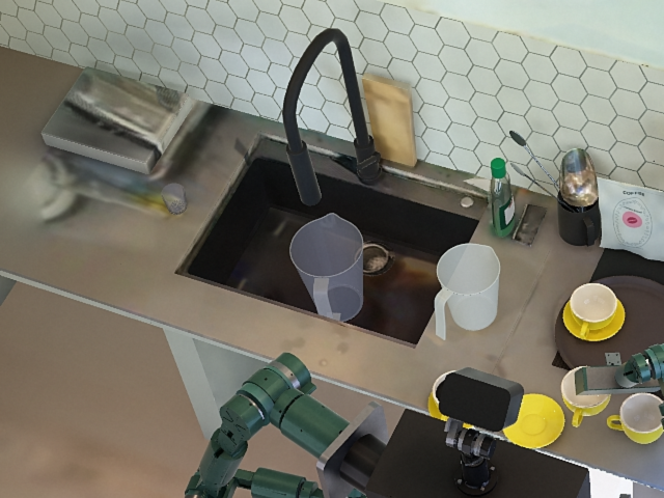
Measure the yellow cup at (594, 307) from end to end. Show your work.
True size ≈ 9.7 cm
Opposite edges: (572, 315), (617, 300)
Size in pixels = √((617 − 572)² + (315 − 300)²) = 47 px
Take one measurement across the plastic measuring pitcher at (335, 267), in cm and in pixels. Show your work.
True size ≈ 14.8 cm
Opposite edges: (304, 283), (363, 254)
Size in pixels = √((363 − 304)² + (283 − 254)²) = 66 px
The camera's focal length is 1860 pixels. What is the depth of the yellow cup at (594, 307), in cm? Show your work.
Distance from the camera = focal length × true size / size in pixels = 1860 × 9.7 / 47 = 383.9 cm
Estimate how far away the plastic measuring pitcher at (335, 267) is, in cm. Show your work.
Distance from the camera = focal length × true size / size in pixels = 1860 × 14.8 / 66 = 417.1 cm
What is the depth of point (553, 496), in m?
2.919
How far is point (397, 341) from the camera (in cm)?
390.9
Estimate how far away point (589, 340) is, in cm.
379.0
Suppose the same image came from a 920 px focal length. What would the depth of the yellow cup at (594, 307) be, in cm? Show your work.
Distance from the camera = focal length × true size / size in pixels = 920 × 9.7 / 47 = 189.9 cm
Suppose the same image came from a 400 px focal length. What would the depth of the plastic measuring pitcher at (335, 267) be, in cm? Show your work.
Distance from the camera = focal length × true size / size in pixels = 400 × 14.8 / 66 = 89.7 cm
